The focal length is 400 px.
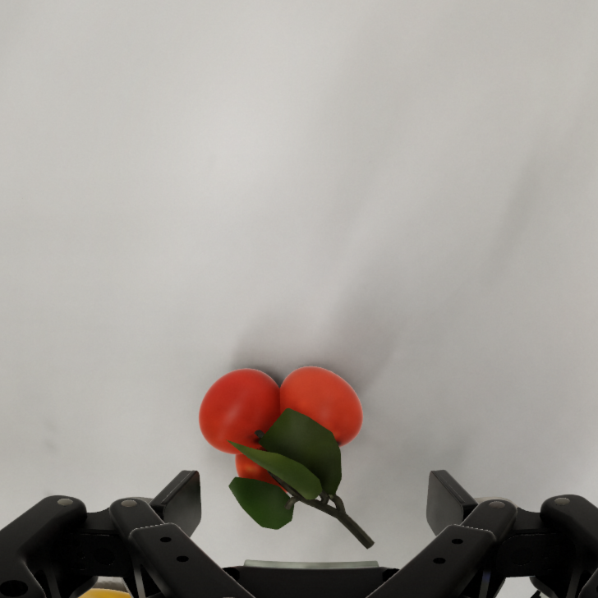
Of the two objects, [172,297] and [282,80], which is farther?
[172,297]

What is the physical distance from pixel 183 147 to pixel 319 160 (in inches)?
2.76

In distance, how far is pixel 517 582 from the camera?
26.2 cm

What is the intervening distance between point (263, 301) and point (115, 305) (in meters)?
0.08

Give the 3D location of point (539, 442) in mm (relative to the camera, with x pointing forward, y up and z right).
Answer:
(227, -99, 160)

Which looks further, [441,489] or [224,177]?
[224,177]

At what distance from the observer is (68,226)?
0.661 ft

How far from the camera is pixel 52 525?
77 mm

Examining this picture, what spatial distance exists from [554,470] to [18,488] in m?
0.41

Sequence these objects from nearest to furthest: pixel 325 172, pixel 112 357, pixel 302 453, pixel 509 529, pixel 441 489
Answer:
pixel 509 529, pixel 441 489, pixel 302 453, pixel 325 172, pixel 112 357

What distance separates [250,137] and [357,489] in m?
0.21

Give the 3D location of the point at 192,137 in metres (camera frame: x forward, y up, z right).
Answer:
(0.191, 0.082, -0.055)

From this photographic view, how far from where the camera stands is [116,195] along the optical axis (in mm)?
198

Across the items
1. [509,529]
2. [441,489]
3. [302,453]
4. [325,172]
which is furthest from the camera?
[325,172]

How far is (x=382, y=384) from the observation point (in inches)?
8.58

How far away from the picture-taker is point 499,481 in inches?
9.21

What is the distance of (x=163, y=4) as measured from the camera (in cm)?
17.3

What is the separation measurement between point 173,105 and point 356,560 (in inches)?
12.40

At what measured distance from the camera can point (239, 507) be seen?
239mm

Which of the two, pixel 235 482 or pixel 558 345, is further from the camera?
pixel 558 345

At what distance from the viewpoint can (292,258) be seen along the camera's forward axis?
0.668ft

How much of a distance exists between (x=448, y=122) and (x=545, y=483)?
0.833ft

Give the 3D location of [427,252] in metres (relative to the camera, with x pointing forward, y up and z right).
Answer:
(0.202, 0.024, 0.067)
